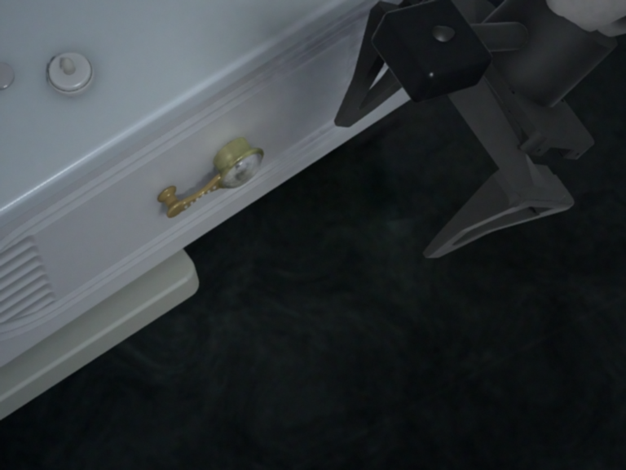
The distance separating point (327,449) and the knobbed off-white disc at pixel (74,82) is roughly 0.51m.
A string stretched from point (531,383) to point (213,308) would measure 0.29m.
Of point (606,334) and the knobbed off-white disc at pixel (74,82), the camera is farther from point (606,334).
